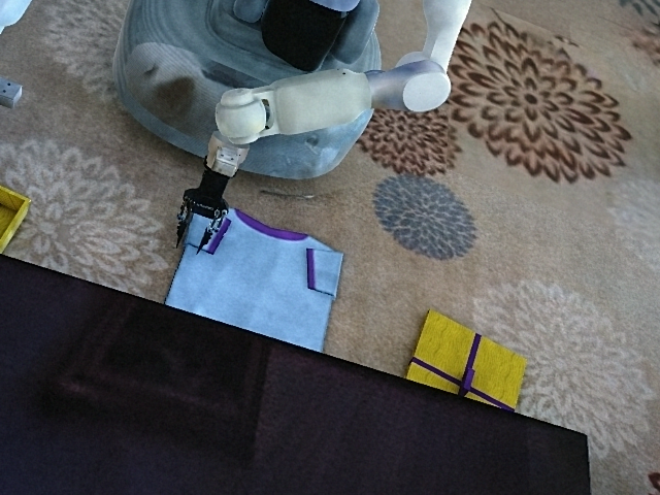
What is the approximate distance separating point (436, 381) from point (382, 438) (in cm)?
77.3

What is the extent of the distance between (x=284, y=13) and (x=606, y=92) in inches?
51.94

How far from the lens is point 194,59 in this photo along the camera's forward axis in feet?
7.72

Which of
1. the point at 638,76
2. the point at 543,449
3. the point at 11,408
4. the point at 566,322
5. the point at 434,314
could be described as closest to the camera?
the point at 11,408

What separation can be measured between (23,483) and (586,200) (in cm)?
190.5

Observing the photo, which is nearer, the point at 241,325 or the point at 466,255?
the point at 241,325

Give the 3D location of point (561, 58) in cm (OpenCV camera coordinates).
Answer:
(65.4, -53.4, 329.6)

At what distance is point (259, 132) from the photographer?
2.20 m

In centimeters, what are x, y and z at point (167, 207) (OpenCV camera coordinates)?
(-33.4, -8.2, 240.3)

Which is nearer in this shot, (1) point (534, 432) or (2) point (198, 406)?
(2) point (198, 406)

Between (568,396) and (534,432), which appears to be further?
(568,396)

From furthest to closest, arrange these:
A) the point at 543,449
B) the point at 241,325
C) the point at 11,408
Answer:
the point at 241,325
the point at 543,449
the point at 11,408

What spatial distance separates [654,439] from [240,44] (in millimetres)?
1215

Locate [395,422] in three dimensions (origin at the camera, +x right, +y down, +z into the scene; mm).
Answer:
(91, 243, 1626)

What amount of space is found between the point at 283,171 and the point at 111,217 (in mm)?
379

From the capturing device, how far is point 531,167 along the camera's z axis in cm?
293.8

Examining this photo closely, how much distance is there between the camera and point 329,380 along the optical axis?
64.08 inches

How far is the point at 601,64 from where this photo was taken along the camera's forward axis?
3.35 m

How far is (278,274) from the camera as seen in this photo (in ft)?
7.87

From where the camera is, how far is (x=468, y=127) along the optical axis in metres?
2.94

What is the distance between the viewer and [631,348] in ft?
8.74

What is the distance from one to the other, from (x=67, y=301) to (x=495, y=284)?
1300 millimetres

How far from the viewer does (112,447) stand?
1440mm
